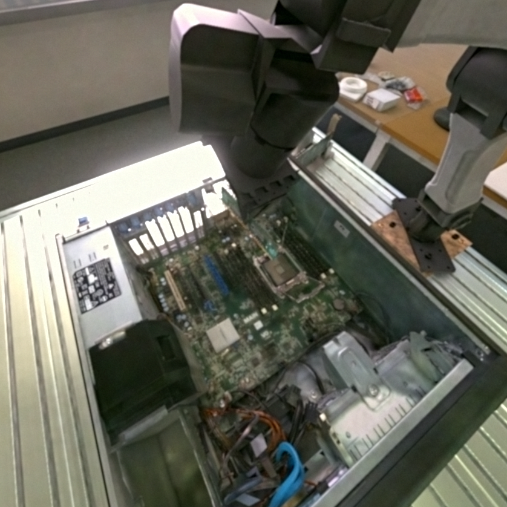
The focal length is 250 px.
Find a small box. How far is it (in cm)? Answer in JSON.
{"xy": [380, 97], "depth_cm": 100.7}
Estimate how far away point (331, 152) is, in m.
0.738
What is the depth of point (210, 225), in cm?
55.6
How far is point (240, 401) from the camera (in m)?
0.383
